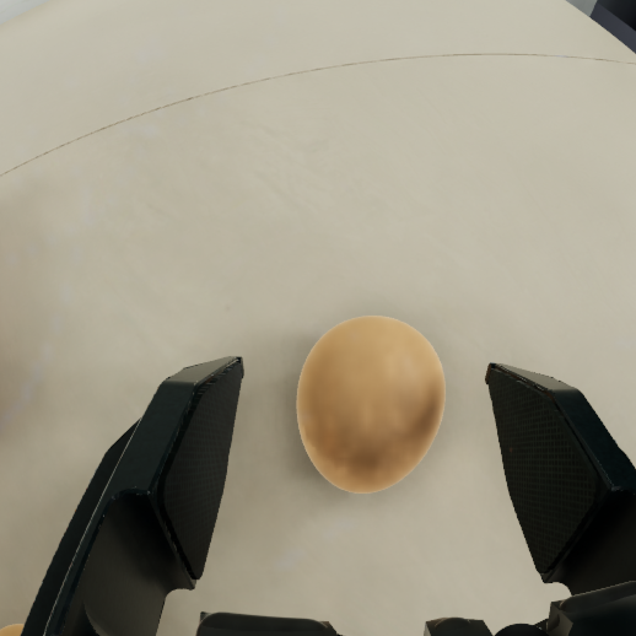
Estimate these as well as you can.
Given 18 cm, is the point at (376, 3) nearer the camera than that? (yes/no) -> No
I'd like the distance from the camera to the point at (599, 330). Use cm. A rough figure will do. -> 15 cm
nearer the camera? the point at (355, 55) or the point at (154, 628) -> The point at (154, 628)
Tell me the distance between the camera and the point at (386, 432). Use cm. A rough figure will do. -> 10 cm
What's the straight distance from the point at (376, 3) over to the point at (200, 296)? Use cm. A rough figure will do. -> 30 cm
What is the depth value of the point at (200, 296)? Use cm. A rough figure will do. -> 16 cm
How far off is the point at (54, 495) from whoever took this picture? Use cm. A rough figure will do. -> 13 cm
